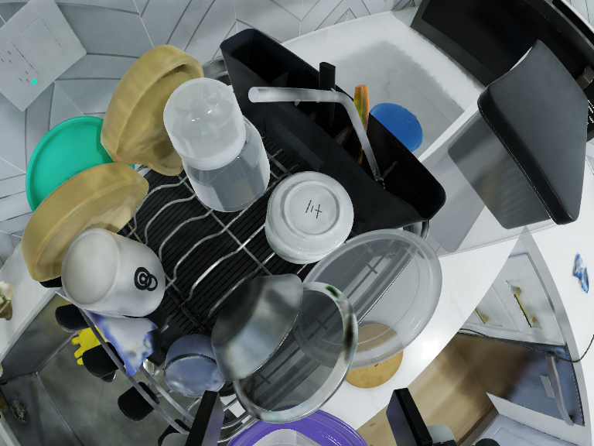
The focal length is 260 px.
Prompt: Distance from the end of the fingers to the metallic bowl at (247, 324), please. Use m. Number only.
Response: 0.085

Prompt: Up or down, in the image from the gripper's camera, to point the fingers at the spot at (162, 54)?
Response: up

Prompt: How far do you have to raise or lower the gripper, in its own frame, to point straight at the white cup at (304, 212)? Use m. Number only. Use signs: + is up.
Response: 0.074

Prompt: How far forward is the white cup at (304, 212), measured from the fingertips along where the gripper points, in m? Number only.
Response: 0.118

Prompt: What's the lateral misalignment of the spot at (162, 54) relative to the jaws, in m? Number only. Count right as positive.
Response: -0.101

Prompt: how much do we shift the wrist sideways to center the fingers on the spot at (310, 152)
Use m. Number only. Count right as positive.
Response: 0.009

